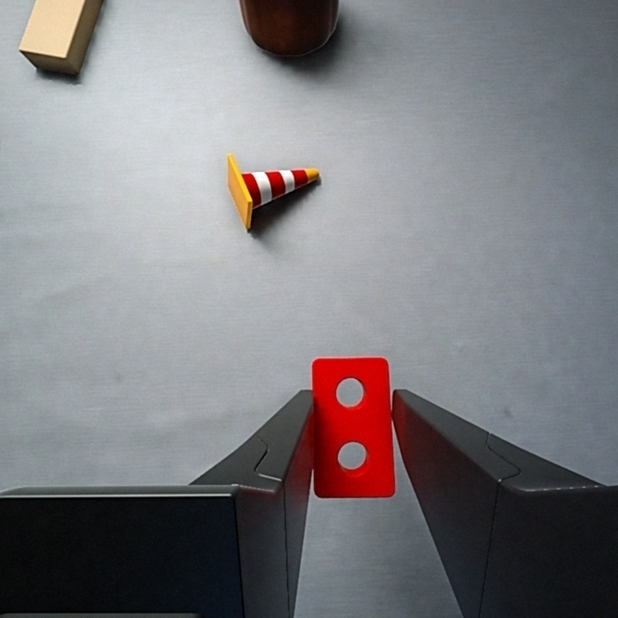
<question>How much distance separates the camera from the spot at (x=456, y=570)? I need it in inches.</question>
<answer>2.6 inches.</answer>
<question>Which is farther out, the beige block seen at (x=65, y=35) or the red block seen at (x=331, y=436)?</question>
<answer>The beige block.</answer>
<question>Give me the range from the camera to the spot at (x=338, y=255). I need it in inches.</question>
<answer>7.0 inches.</answer>
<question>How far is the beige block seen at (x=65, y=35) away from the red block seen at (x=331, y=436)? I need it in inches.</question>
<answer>10.1 inches.</answer>
